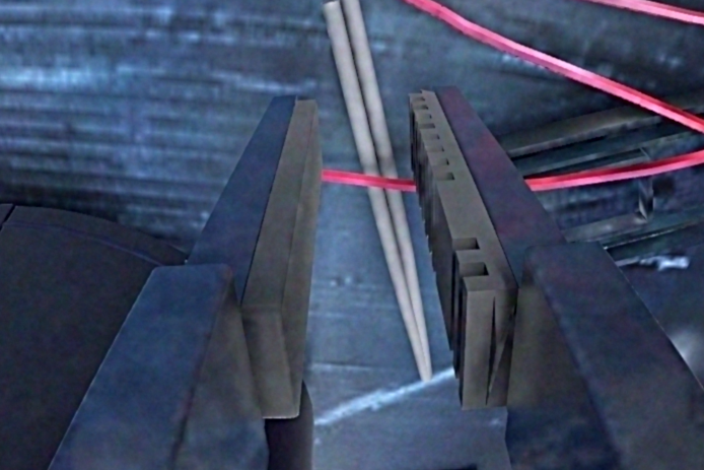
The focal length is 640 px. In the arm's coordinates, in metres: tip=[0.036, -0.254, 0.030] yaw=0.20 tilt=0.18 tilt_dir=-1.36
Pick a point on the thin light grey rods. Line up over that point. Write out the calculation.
Thin light grey rods: pixel (342, 38)
Going straight down, the gripper lands at: (364, 89)
Gap right in the picture ~ -0.003 m
Gap up in the picture ~ 0.011 m
Picture right, in the arm's axes = (cos(yaw), sin(yaw)) = (cos(0.20), sin(0.20)) = (0.980, 0.199)
Picture up, in the arm's axes = (-sin(yaw), cos(yaw)) = (-0.199, 0.980)
Move = gap right * picture right + gap up * picture up = -0.003 * (0.980, 0.199) + 0.011 * (-0.199, 0.980) = (-0.005, 0.010) m
Goal = tip + move = (0.036, -0.254) + (-0.005, 0.010) = (0.031, -0.244) m
Distance to move = sqrt((-0.005)**2 + 0.010**2) = 0.011 m
Lined up before the move (within 0.02 m)? 0.011 < 0.02, so yes
